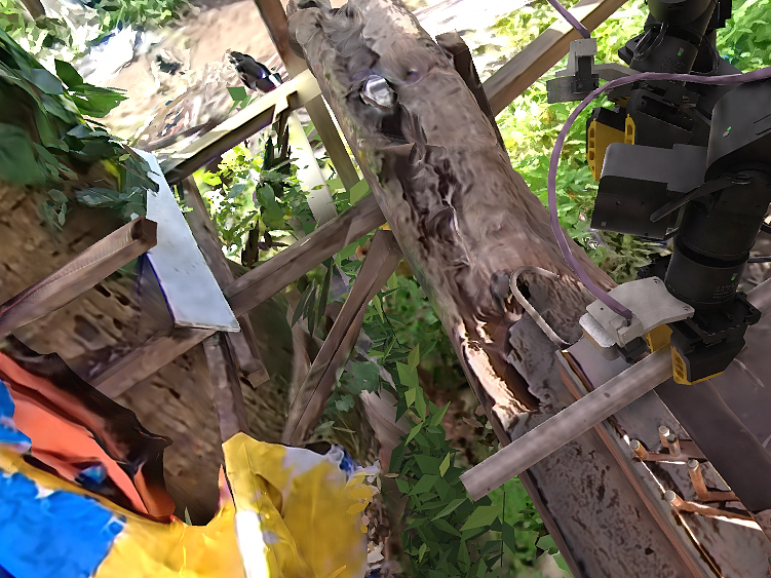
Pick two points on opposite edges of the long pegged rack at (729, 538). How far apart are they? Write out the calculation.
Physical span: about 7.1 cm
Opposite edges: (689, 568), (755, 519)
Span in pixels = sqrt((755 - 689)^2 + (568 - 519)^2) = 82 px
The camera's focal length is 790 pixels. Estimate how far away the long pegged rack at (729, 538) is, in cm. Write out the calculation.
Distance = focal length * physical span / span in pixels = 790 * 7.1 / 82 = 68.4 cm
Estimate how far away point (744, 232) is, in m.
0.608
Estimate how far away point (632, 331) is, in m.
0.634
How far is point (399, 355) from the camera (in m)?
1.870
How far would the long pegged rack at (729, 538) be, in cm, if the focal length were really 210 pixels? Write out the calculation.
Distance = focal length * physical span / span in pixels = 210 * 7.1 / 82 = 18.2 cm
